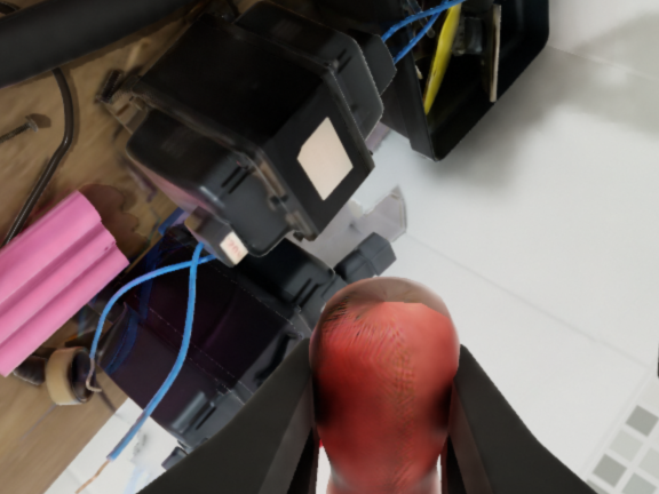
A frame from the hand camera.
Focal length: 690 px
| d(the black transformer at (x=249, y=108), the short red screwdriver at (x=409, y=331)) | 32cm. |
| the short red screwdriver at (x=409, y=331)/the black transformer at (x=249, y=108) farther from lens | The black transformer. |
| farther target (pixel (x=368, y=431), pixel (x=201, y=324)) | Pixel (x=201, y=324). |
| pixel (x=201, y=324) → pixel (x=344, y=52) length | 19cm. |
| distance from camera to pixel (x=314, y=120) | 39cm. |
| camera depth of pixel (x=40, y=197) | 43cm. |
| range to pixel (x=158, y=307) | 47cm. |
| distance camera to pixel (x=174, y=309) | 47cm. |
